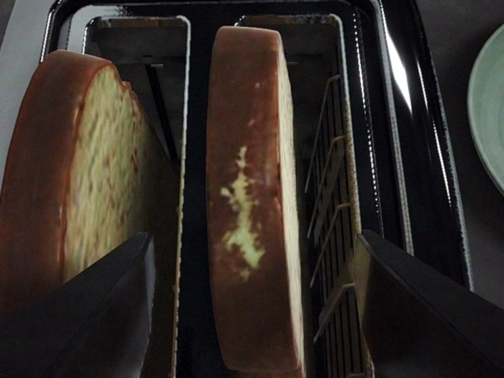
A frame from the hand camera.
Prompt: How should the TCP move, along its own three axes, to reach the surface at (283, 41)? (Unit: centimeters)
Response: right by 1.6, up by 2.1, forward by 11.6

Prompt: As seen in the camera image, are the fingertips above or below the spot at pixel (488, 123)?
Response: Below.

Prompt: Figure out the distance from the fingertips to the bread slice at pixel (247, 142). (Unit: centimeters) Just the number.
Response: 3.0

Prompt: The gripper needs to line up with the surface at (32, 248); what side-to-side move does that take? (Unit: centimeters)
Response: left by 5.0

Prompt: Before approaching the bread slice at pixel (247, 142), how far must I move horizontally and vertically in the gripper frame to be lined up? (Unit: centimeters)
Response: left by 0.1, up by 1.6

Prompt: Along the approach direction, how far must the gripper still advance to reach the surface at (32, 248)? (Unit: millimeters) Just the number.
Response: 10

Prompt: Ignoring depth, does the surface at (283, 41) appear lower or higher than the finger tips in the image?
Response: Higher.

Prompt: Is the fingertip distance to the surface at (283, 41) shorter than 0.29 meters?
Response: Yep.

